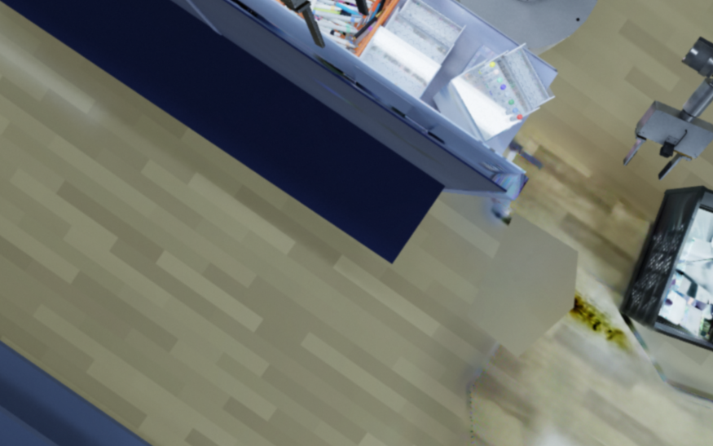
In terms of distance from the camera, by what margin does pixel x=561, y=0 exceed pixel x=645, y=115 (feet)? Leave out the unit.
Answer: 2.1
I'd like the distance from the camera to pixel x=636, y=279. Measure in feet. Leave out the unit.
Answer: 8.7
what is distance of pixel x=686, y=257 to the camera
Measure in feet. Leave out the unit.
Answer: 8.1
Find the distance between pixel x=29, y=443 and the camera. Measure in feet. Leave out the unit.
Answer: 7.4
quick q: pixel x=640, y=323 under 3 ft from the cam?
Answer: No
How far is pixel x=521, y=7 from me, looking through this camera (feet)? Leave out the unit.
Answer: 7.7
